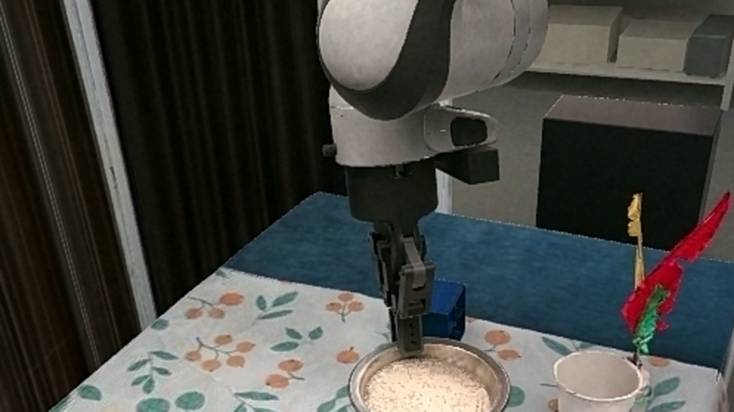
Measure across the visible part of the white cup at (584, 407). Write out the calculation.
Actual size ≈ 6.0 cm
Opposite edges: (558, 407), (632, 407)
Size in pixels = 632 - 558 = 74 px
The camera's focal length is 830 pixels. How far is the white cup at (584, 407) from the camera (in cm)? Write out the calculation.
Depth = focal length * actual size / size in pixels = 830 * 6.0 / 74 = 67.3 cm
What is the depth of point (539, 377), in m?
0.840
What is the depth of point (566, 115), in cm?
225.6
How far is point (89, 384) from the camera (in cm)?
88.3
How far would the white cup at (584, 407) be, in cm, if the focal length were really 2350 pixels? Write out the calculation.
Depth = focal length * actual size / size in pixels = 2350 * 6.0 / 74 = 190.5 cm
